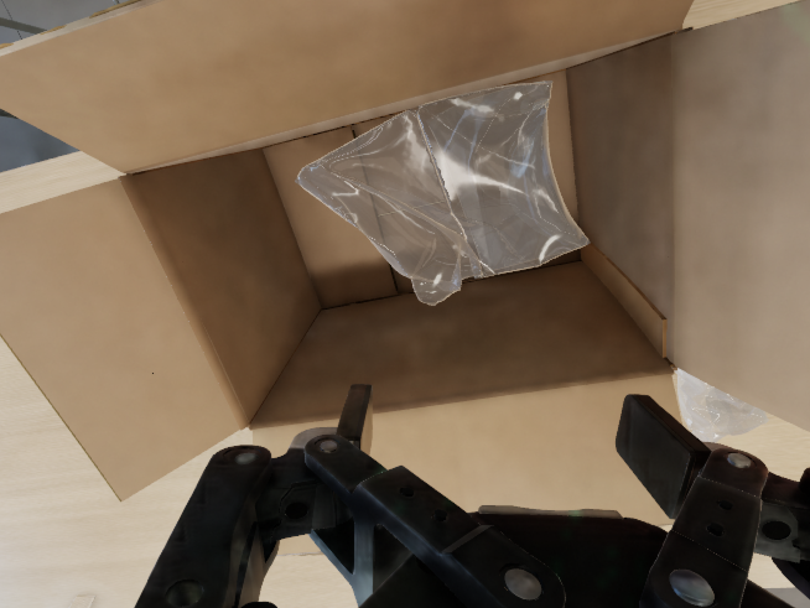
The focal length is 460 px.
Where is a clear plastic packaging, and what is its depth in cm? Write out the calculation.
Pixel: (466, 178)
Endpoints: (414, 107), (479, 278)
Size in the image = √((479 - 414)² + (278 - 107)²) = 183 px
Physical size ≈ 16.8 cm
Distance = focal length × physical size / size in the image = 460 × 16.8 / 183 = 42.2 cm
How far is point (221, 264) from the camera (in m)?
0.385
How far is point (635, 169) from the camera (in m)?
0.330
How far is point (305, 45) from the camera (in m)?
0.208
